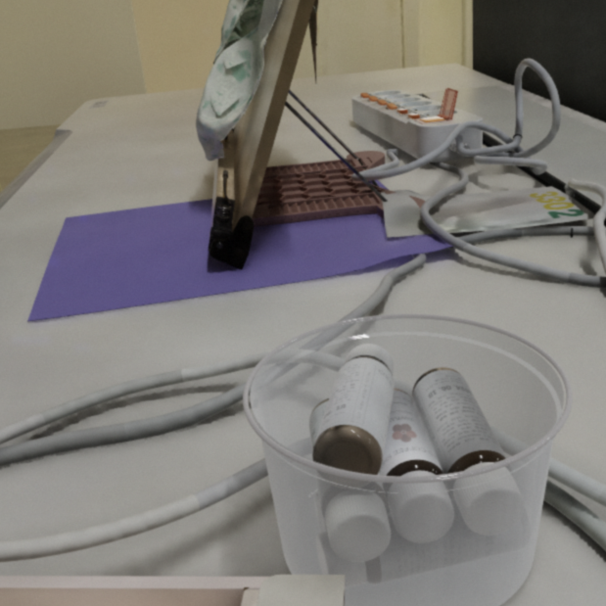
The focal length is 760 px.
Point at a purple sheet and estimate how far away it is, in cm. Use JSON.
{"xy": [94, 270], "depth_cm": 61.9}
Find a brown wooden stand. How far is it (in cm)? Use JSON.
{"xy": [308, 195], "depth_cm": 73.8}
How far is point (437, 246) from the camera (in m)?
0.580
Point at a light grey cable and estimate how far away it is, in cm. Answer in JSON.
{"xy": [40, 449], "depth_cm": 37.9}
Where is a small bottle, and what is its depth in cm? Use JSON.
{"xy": [358, 430], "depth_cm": 25.1}
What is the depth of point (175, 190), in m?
0.834
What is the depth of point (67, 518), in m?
0.337
